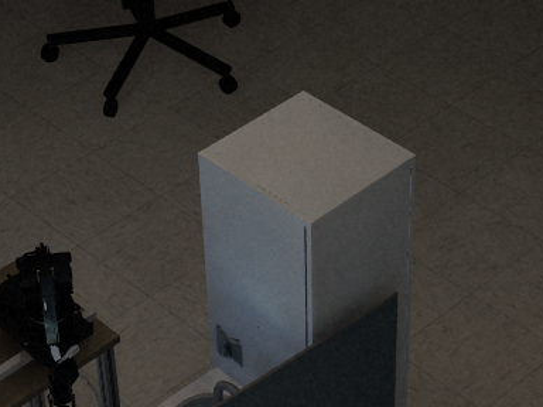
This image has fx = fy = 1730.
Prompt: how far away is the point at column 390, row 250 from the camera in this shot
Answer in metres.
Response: 3.44 m or so.

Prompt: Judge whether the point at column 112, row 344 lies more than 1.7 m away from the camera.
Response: Yep.

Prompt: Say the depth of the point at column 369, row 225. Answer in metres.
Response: About 3.34 m.

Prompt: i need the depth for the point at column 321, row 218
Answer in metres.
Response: The depth is 3.20 m.

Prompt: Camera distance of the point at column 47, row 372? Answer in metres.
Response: The point at column 47, row 372 sits about 3.58 m away.

